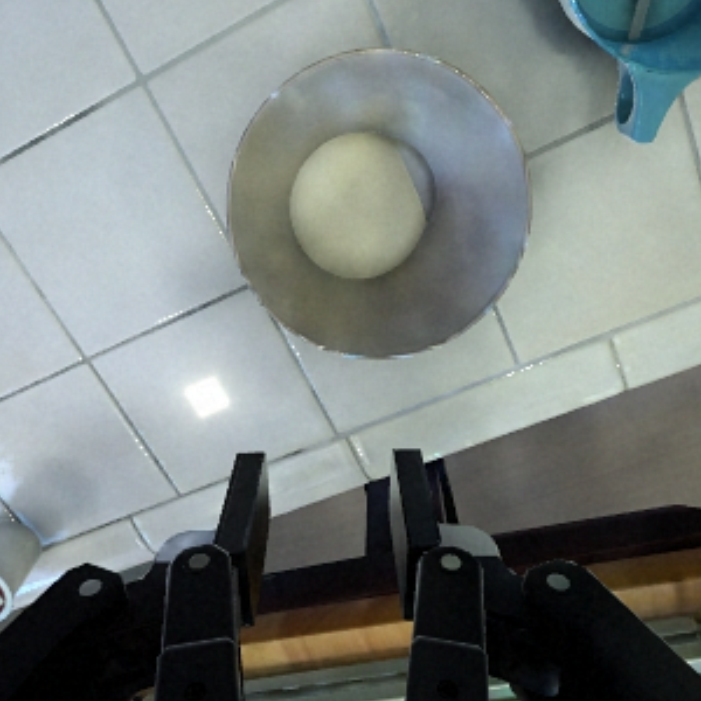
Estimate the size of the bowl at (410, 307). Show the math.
Actual size: about 12.8 cm
Edge pixels: (379, 46), (379, 359)
Size in pixels = 359 - 46 = 313 px
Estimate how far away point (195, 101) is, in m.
0.292
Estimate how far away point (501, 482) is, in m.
1.462
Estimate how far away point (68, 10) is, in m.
0.280
